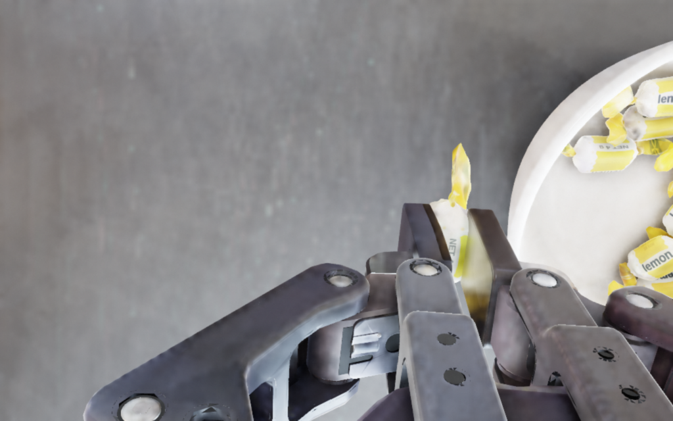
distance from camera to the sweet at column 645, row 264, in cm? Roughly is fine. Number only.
27
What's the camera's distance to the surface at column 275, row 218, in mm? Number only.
286
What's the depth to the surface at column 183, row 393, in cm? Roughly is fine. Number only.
8
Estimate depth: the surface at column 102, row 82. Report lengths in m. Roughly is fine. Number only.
0.26
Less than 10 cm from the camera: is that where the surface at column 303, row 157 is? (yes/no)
No.
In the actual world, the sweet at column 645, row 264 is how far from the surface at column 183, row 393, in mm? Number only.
245
